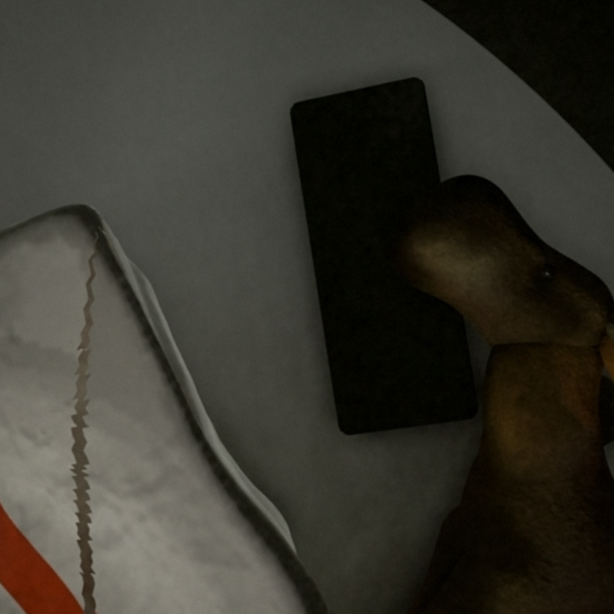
<question>the spot at pixel (450, 4) or the black rectangular slab located at (405, 362) nearer to camera</question>
<answer>black rectangular slab located at (405, 362)</answer>
<question>Which is at less depth: the spot at pixel (49, 57) or the spot at pixel (99, 247)?</question>
<answer>spot at pixel (99, 247)</answer>
<question>the depth at the spot at pixel (273, 572)? [centimeters] Leave out the unit.</question>
<answer>15.2</answer>
